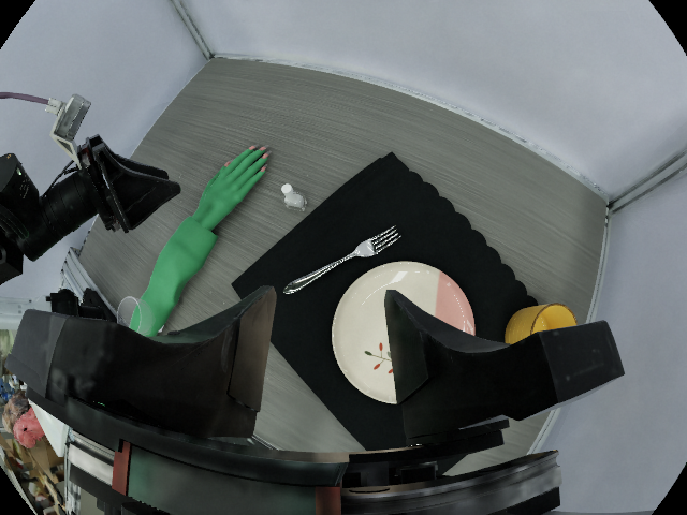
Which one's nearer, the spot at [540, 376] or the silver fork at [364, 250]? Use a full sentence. Between the silver fork at [364, 250] and the spot at [540, 376], the nearer to the camera turns out to be the spot at [540, 376].
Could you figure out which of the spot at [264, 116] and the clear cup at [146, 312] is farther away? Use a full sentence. Between the spot at [264, 116] and the clear cup at [146, 312], the more distant from the lens is the spot at [264, 116].
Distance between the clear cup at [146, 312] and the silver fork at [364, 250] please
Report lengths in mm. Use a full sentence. As the crow flies, the clear cup at [146, 312] to the silver fork at [364, 250] is 383 mm.
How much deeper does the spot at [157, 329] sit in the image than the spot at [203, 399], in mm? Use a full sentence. The distance from the camera to the spot at [157, 329] exceeds that to the spot at [203, 399] by 346 mm.
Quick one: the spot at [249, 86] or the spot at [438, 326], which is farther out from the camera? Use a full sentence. Of the spot at [438, 326] and the spot at [249, 86], the camera is farther from the spot at [249, 86].
